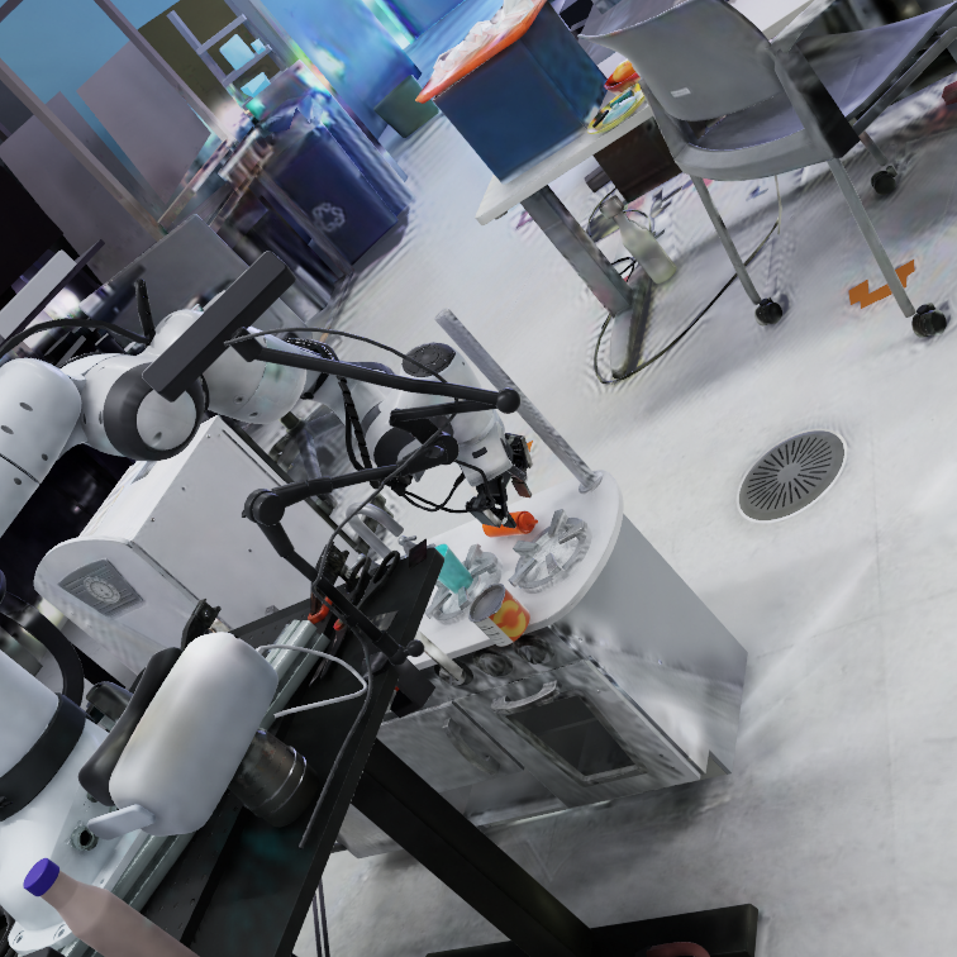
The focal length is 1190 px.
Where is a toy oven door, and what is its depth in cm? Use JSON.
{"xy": [548, 727], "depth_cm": 178.4}
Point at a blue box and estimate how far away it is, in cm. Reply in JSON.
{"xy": [542, 67], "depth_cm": 270.5}
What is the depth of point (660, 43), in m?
2.24
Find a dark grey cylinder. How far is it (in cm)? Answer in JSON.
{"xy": [274, 785], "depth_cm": 113.7}
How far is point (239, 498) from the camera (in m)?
1.94
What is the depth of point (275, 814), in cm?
114.7
